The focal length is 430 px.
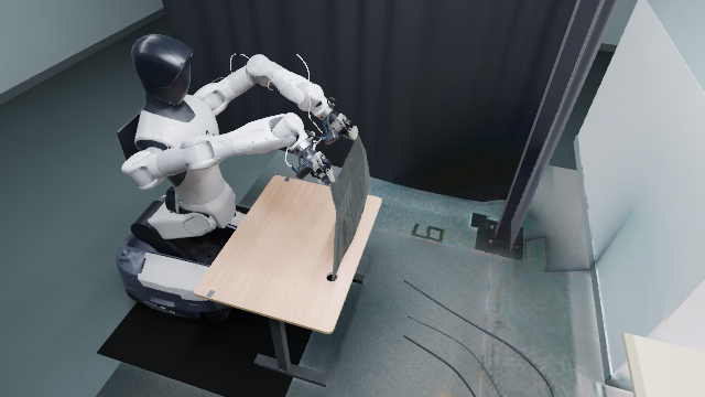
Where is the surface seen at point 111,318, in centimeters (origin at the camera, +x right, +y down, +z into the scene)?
(-130.7, 64.9, 233.0)

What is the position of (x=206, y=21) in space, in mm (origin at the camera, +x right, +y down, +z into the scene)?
(-975, -1181, 2865)

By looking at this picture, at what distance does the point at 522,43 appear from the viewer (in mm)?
2269

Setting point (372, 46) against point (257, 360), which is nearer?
point (257, 360)

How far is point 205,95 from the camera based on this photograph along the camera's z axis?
186.4 centimetres

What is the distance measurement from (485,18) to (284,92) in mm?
1221

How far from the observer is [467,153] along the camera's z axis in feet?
9.113

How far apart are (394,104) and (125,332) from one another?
2.014 meters

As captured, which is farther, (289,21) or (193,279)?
(289,21)

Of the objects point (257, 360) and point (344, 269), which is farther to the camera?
point (257, 360)

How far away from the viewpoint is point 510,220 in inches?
104.86

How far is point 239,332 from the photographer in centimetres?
227.5

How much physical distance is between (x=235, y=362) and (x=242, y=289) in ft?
2.038

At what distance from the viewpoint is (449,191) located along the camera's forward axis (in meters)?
3.023

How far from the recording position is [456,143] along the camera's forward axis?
2.768 meters

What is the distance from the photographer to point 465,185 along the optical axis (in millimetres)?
2951

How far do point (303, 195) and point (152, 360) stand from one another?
1117 mm

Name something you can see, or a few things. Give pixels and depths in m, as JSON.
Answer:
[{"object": "dark grey pleated skirt", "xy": [348, 217], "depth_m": 1.795}]
